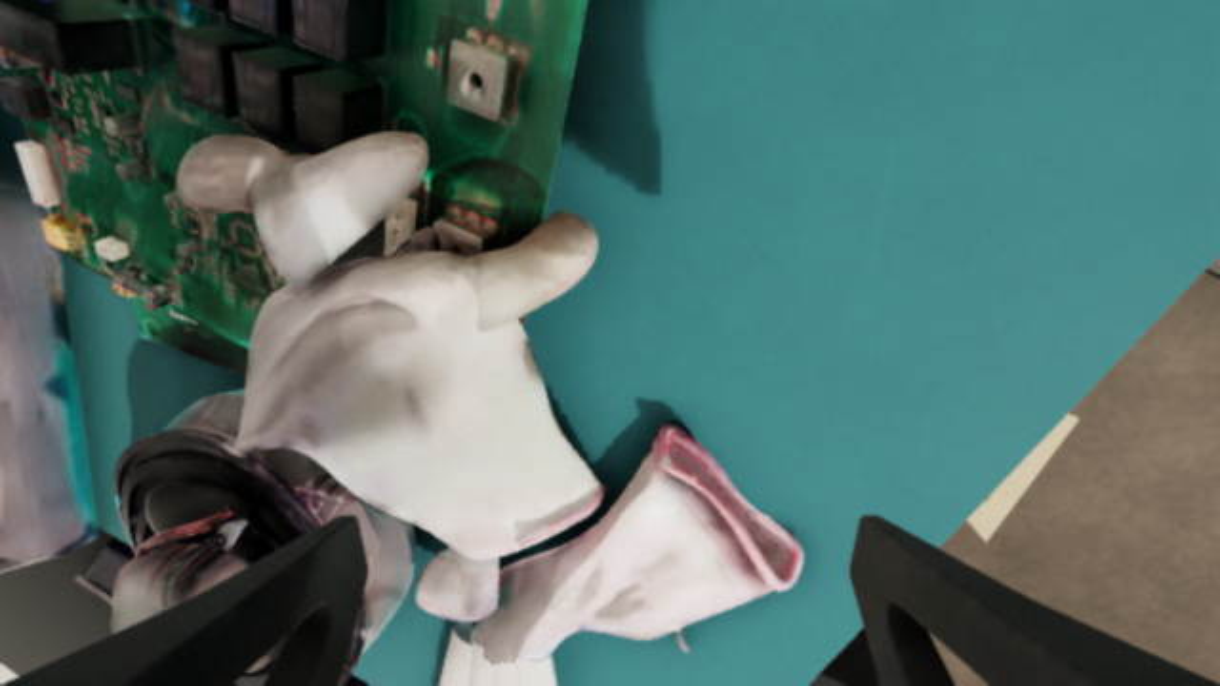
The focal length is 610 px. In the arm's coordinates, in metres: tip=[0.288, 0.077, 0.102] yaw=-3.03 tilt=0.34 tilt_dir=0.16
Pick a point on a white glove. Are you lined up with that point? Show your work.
White glove: pixel (441, 380)
Going straight down, the gripper lands at: (709, 337)
Error right in the image ≈ -0.064 m
Error up in the image ≈ -0.001 m
Image right, in the arm's axes = (cos(yaw), sin(yaw)) = (cos(-3.03), sin(-3.03)) = (-0.994, -0.111)
Image up, in the arm's axes = (-sin(yaw), cos(yaw)) = (0.111, -0.994)
Move = error right × image right + error up × image up = -0.064 × (-0.994, -0.111) + (-0.001) × (0.111, -0.994) = (0.064, 0.008) m
New position = tip + move = (0.288, 0.077) + (0.064, 0.008) = (0.352, 0.085) m
Distance to move = √(0.064² + 0.008²) = 0.064 m
Lined up (within 0.02 m)? 0.064 ≥ 0.02, so no
